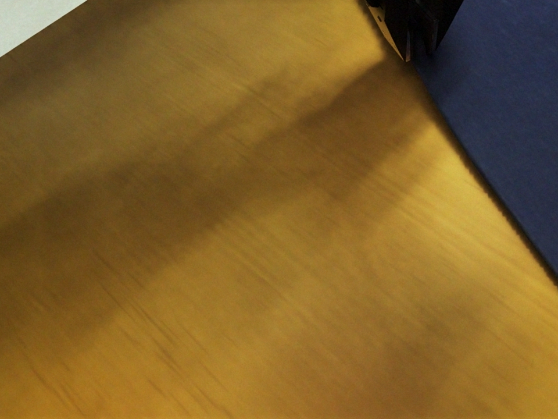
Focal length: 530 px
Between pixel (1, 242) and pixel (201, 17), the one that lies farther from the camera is pixel (201, 17).
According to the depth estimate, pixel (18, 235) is 11.6in from the camera.
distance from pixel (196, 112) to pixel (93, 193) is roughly 3.0in
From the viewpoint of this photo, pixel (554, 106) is 11.1in away.
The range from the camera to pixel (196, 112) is 12.7in.
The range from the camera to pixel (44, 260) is 11.2in.
